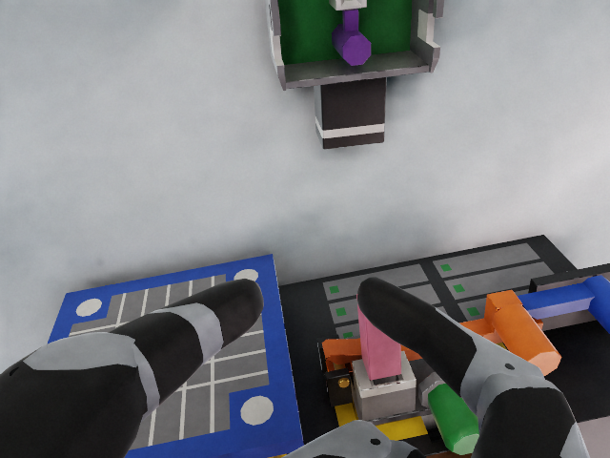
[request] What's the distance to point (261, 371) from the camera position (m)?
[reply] Point (261, 371) sits about 0.213 meters away.
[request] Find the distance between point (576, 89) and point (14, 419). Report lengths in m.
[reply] Roughly 0.282 meters.
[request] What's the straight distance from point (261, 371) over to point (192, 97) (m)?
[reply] roughly 0.129 meters
